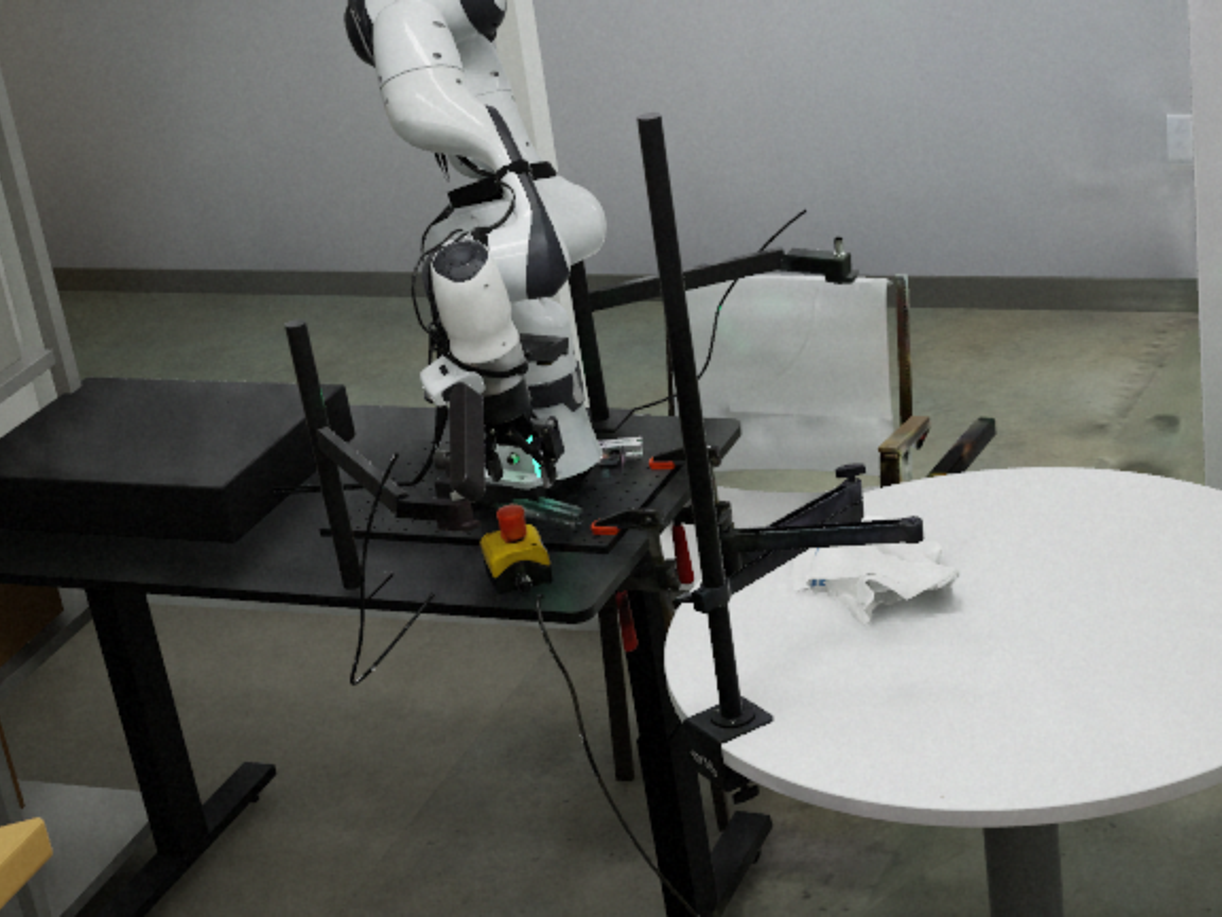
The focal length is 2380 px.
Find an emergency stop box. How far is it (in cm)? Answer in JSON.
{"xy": [512, 550], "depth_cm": 312.1}
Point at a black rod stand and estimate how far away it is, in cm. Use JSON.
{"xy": [654, 162], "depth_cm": 261.9}
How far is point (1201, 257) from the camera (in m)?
3.957
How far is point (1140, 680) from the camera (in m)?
2.908
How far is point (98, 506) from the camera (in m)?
3.449
